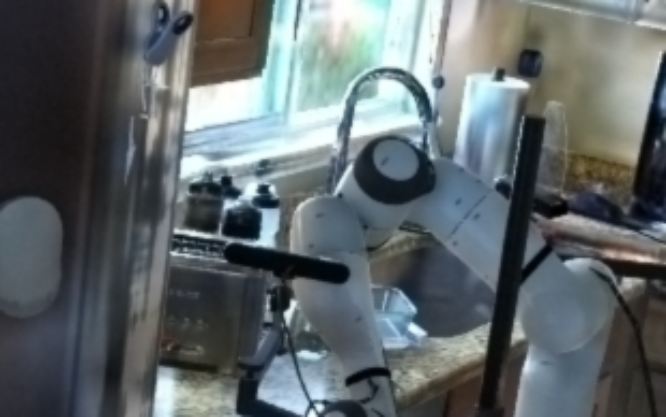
> How far into the scene is point (134, 24), counting from the camera (metres)?
Its depth is about 1.97 m.
> distance from camera to point (11, 407) (metres)?
Depth: 1.94 m.
> does point (267, 394) exceed 7 m in distance from the camera
True or false?
false
> Estimate how far point (11, 407) lies from point (267, 394) in the physical scene. [metres]
Looks like 1.15 m.
> What distance is point (132, 351) from the camera at (metres)?
About 2.12 m from the camera.
> Let me know the depth of point (454, 228). [metres]
I'd estimate 2.76 m.
